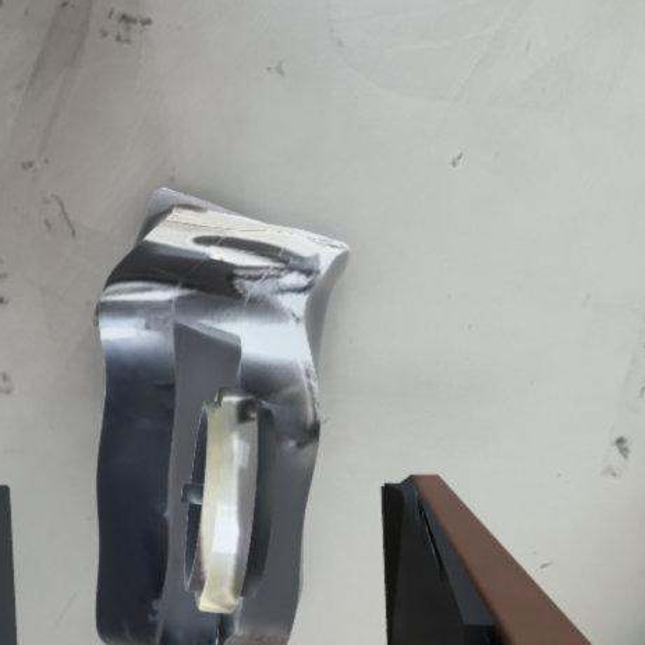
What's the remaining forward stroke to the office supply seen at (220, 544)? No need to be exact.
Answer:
Roughly 6 in
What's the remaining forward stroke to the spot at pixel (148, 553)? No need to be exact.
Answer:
Roughly 8 in
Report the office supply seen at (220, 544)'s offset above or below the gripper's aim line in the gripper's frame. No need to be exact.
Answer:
Down 3 in
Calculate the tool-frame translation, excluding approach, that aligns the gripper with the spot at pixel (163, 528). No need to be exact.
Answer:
Left 1 in, down 3 in
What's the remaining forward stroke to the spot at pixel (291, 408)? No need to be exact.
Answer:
Roughly 8 in
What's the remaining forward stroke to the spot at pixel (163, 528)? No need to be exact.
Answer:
Roughly 8 in
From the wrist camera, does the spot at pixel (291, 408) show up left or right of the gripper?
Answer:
Right
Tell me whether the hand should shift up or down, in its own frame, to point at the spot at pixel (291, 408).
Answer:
Down
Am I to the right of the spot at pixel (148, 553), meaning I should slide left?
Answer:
Yep
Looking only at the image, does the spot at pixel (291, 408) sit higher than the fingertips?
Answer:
Yep
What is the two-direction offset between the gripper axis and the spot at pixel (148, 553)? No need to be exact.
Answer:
Left 1 in, down 4 in
